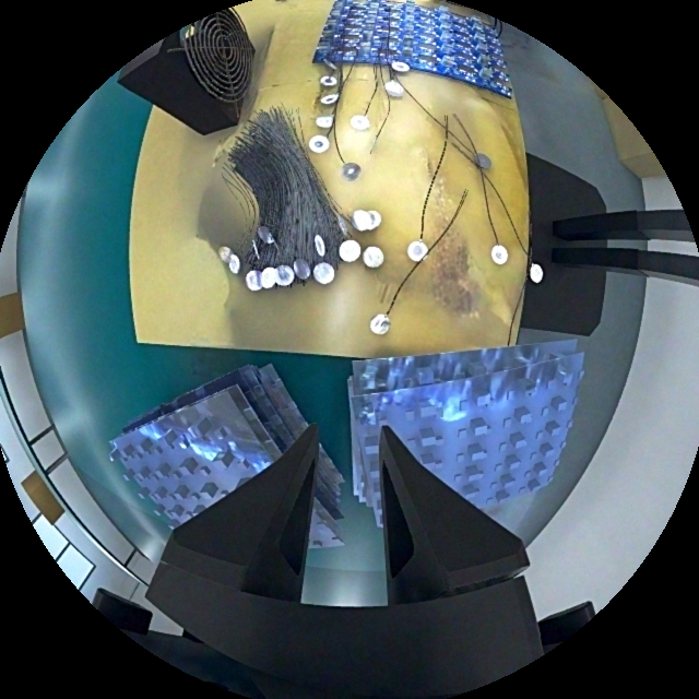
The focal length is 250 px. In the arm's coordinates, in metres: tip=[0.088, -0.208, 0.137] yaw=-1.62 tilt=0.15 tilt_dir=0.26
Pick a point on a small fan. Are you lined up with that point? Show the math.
Small fan: pixel (222, 96)
Spot straight below the gripper: (355, 375)
Error right in the image ≈ -0.136 m
Error up in the image ≈ 0.257 m
Image right, in the arm's axes = (cos(yaw), sin(yaw)) = (cos(-1.62), sin(-1.62)) = (-0.049, -0.999)
Image up, in the arm's axes = (-sin(yaw), cos(yaw)) = (0.999, -0.049)
Move = error right × image right + error up × image up = -0.136 × (-0.049, -0.999) + 0.257 × (0.999, -0.049) = (0.263, 0.123) m
New position = tip + move = (0.088, -0.208) + (0.263, 0.123) = (0.351, -0.085) m
Length of the move = √(0.263² + 0.123²) = 0.290 m
Lined up (within 0.02 m)? 0.290 ≥ 0.02, so no
